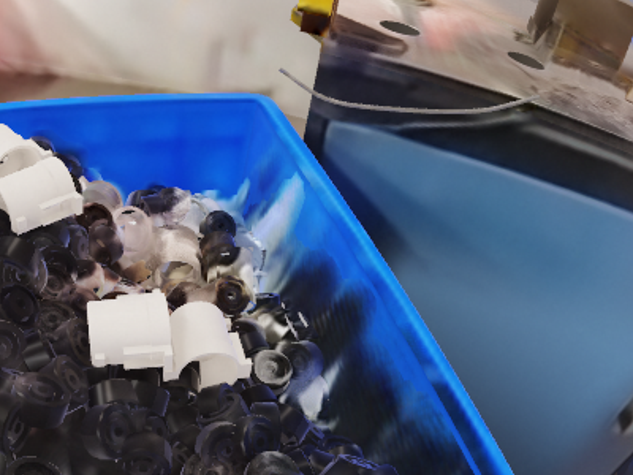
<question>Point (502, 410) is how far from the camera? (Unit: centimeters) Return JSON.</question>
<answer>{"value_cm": 69.3}</answer>
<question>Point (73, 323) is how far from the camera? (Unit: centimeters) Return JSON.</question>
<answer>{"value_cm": 29.8}</answer>
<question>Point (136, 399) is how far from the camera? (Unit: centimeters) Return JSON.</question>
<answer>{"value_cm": 29.5}</answer>
